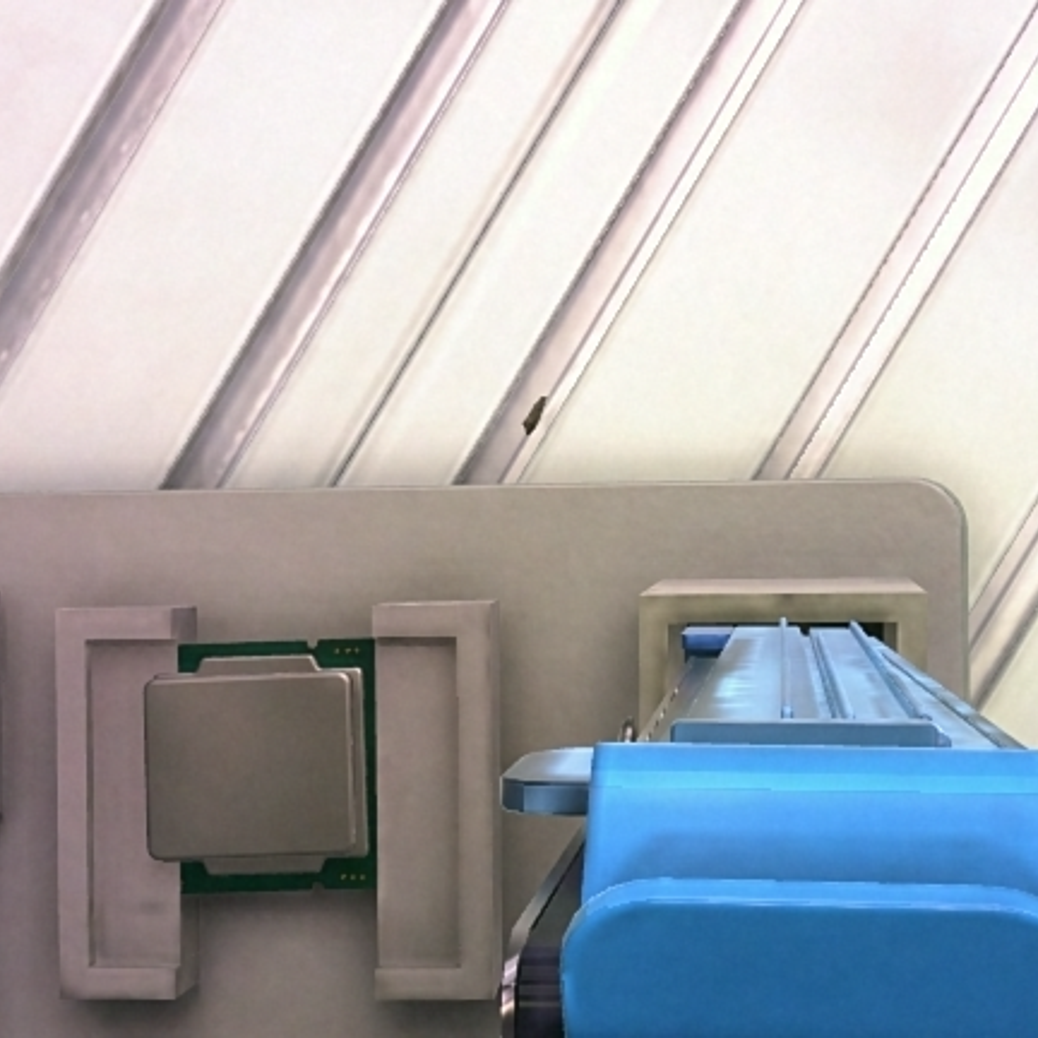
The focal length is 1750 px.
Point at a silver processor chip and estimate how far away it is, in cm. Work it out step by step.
Pixel: (234, 758)
Opposite edges: (257, 641), (265, 891)
Apparent size = √((265 − 257)² + (891 − 641)²) = 250 px
True size ≈ 3.7 cm
Depth = focal length × true size / apparent size = 1750 × 3.7 / 250 = 25.9 cm
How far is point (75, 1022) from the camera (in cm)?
27.3
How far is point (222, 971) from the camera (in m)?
0.272
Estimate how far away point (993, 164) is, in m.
0.284
